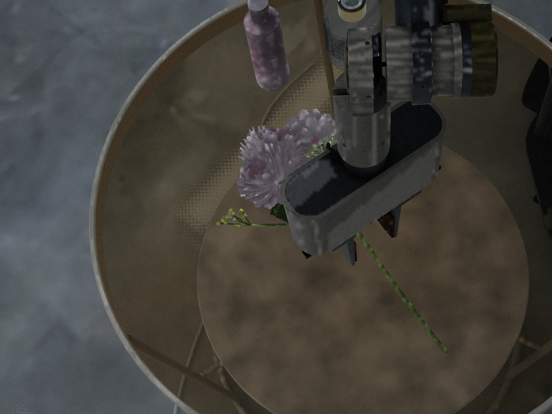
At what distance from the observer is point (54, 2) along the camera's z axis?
5.734 ft

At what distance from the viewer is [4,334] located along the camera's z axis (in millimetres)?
1462

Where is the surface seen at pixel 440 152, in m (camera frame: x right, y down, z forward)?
(0.142, -0.047, 0.752)

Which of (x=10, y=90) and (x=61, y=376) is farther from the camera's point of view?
(x=10, y=90)

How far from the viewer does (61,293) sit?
4.861ft

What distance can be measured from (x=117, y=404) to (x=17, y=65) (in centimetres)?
70.4

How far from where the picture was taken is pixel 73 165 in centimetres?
158.4

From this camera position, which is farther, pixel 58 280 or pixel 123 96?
pixel 123 96

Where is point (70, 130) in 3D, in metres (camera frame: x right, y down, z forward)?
(-0.379, -0.140, 1.616)

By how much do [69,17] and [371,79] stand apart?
1274 mm

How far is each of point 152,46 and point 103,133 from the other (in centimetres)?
20.1

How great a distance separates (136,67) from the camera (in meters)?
1.66

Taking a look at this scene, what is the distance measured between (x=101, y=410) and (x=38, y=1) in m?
0.84

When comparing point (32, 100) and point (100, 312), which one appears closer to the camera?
point (100, 312)

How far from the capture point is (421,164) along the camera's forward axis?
74.1 centimetres

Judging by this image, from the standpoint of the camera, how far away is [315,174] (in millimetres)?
719

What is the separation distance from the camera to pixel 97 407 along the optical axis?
1.39 meters
